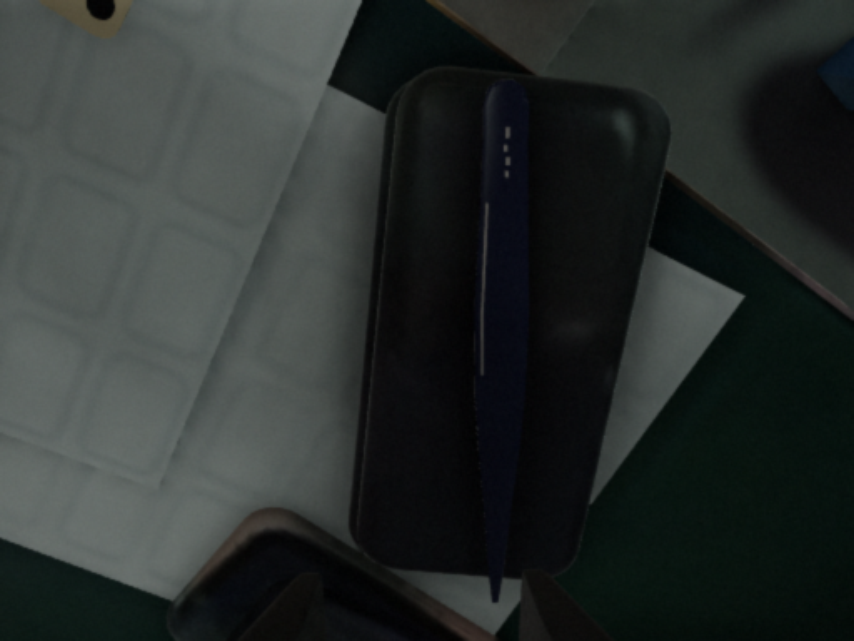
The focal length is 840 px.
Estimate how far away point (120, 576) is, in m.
0.228
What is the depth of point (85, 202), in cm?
18.5
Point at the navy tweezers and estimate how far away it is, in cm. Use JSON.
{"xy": [507, 317], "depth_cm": 17.3}
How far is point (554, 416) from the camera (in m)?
0.188
